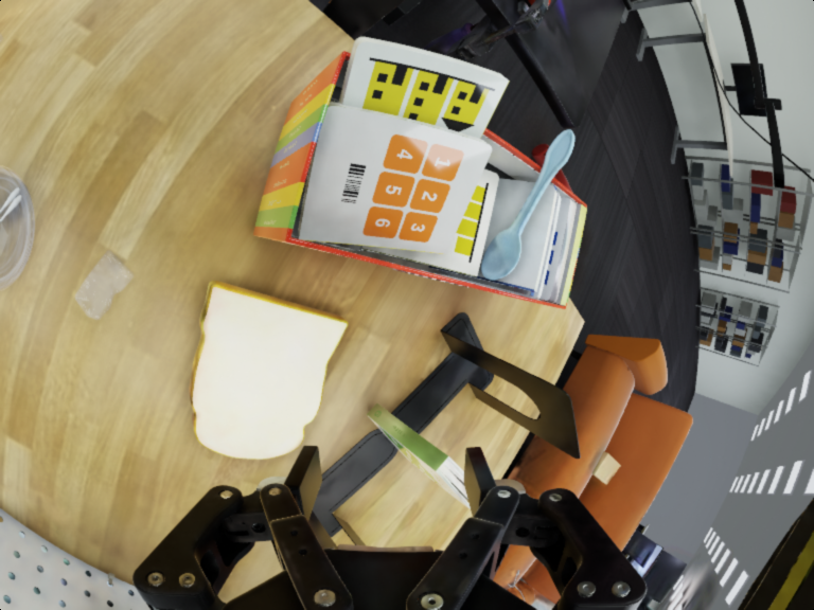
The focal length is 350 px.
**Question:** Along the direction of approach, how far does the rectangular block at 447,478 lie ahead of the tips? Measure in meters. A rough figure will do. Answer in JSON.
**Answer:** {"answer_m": 0.07}

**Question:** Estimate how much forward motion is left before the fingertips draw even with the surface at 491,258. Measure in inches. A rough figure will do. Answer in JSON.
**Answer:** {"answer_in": 5}

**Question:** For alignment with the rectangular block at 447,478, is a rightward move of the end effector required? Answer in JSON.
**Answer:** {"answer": true}

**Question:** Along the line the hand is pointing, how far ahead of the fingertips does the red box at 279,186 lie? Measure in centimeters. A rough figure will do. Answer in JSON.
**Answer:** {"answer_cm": 4}

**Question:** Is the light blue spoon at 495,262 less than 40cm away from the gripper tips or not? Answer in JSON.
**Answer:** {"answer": true}

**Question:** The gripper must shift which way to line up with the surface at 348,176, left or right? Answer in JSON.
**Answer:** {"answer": "left"}

